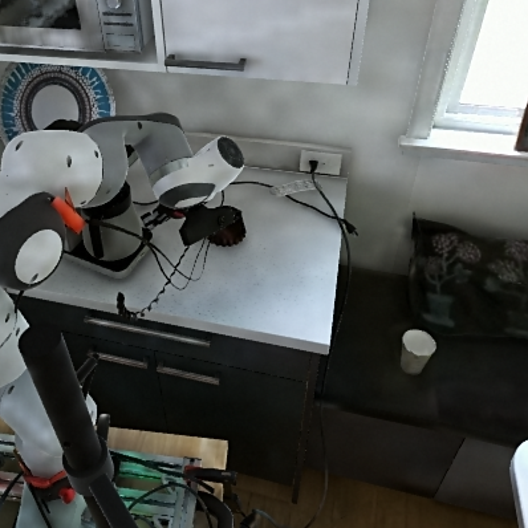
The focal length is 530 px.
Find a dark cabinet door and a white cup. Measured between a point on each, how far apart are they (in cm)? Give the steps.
Dark cabinet door: at (190, 394), depth ≈ 153.2 cm
White cup: at (411, 346), depth ≈ 156.1 cm
Difference in the image plane ≈ 66.4 cm
Depth difference = 156.1 - 153.2 = 2.9 cm
Straight-line distance = sqrt(difference in the image plane^2 + depth difference^2) = sqrt(66.4^2 + 2.9^2) = 66.5 cm
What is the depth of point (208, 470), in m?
1.04
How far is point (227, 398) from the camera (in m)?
1.49
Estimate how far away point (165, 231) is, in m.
1.52
